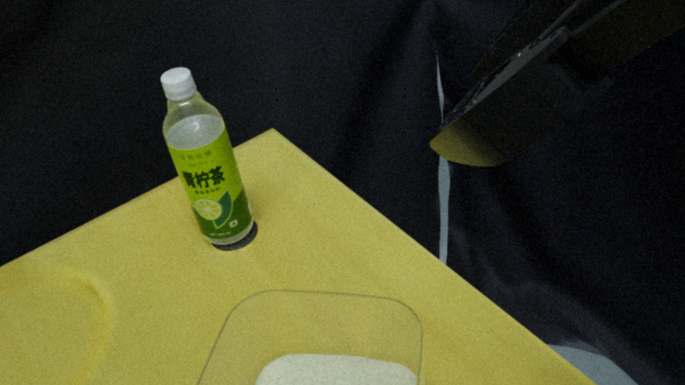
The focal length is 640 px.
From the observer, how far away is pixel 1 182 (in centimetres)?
91.4

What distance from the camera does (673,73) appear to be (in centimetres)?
89.0

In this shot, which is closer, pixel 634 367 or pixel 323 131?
pixel 323 131

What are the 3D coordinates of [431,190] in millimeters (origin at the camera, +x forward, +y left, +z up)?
(1459, -205, 4)

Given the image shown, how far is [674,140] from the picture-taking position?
93.9cm

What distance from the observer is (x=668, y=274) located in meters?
1.067

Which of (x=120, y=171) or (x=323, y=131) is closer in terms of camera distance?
(x=120, y=171)

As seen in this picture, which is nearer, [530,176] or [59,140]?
[59,140]

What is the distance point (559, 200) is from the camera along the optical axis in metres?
1.293

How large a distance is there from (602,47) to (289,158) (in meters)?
0.672

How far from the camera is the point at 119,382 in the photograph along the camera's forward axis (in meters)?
0.632

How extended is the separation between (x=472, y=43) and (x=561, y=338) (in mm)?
685

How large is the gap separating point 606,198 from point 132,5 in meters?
0.872

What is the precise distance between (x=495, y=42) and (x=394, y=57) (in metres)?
0.863

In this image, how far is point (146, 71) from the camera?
3.322 feet

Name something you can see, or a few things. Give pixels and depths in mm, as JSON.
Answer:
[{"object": "green tea bottle", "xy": [197, 166], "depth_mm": 671}, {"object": "clear container", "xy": [224, 372], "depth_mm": 522}, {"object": "greyish white slab", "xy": [362, 373], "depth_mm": 564}]

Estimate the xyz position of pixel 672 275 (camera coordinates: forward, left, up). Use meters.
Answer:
(1.058, -0.553, -0.140)

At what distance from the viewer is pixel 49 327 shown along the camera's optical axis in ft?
2.290
